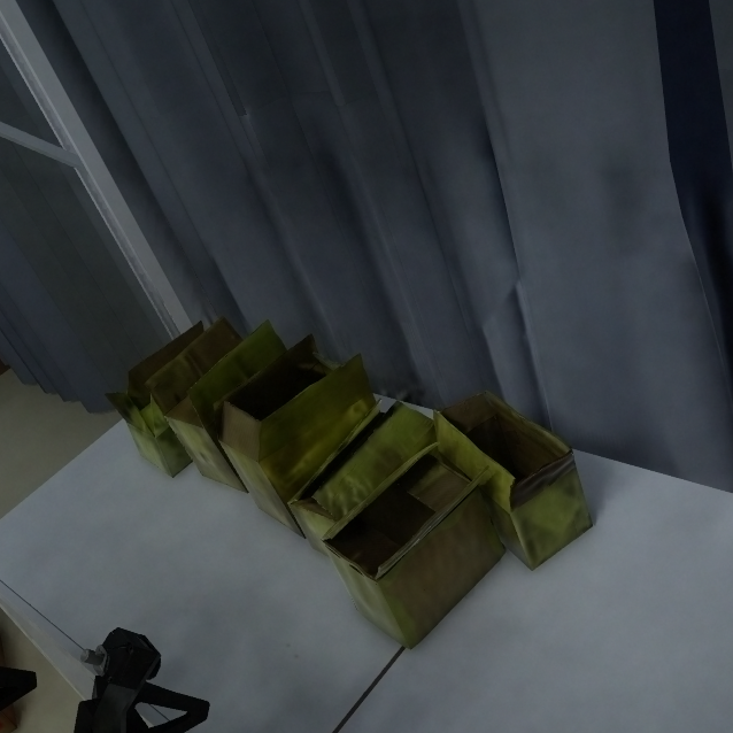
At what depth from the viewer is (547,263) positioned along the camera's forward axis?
2.642 ft

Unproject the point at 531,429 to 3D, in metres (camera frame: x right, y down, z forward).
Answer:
(0.164, 0.062, 0.829)

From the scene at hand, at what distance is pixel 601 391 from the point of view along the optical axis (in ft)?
2.84

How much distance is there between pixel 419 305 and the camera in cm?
104.1

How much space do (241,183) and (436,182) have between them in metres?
0.42

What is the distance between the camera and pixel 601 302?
0.79m

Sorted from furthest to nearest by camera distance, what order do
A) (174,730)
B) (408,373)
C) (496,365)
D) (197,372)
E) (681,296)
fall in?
(408,373) > (197,372) > (496,365) > (681,296) > (174,730)

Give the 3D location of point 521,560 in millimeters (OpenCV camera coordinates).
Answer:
(157, 196, 843)

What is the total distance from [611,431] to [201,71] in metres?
0.70

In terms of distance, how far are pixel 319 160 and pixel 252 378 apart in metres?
0.29

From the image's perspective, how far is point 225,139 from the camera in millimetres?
1177

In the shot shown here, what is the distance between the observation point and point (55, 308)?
81.24 inches

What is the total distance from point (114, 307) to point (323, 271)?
2.303 ft

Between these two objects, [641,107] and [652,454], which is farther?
[652,454]

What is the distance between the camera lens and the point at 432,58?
30.76 inches

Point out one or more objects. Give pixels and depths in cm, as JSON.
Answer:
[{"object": "yellow-green cardboard box", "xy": [404, 573], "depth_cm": 76.6}]

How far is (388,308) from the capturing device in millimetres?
1154

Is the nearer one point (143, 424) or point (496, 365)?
point (496, 365)
